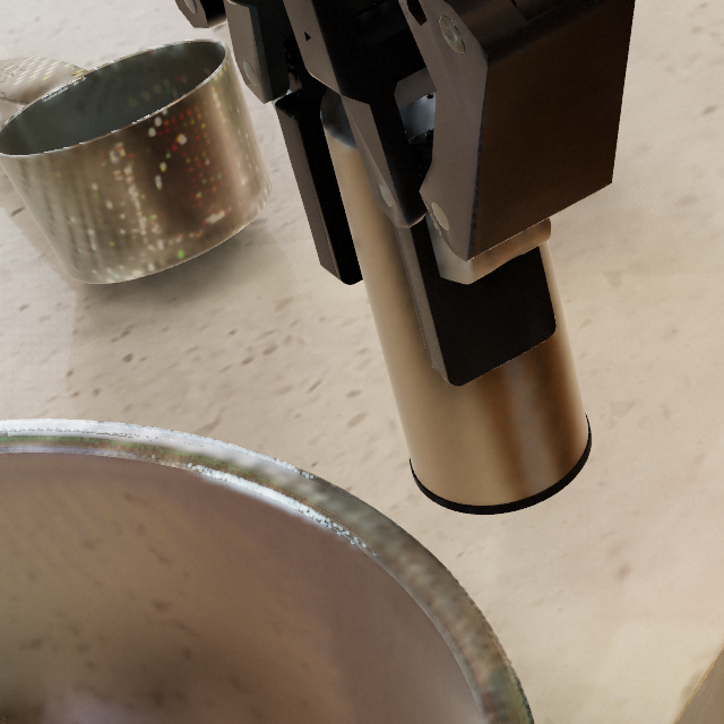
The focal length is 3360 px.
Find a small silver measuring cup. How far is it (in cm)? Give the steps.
Location: (109, 163)
Opposite edges: (8, 176), (261, 149)
Span in the image = √((261 − 8)² + (176 − 149)²) = 254 px
True span ≈ 5.2 cm
Distance from the camera = focal length × true span ÷ span in the image = 3360 × 5.2 ÷ 254 = 68.8 cm
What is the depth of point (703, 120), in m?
0.728
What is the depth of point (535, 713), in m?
0.603
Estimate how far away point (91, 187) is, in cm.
67.8
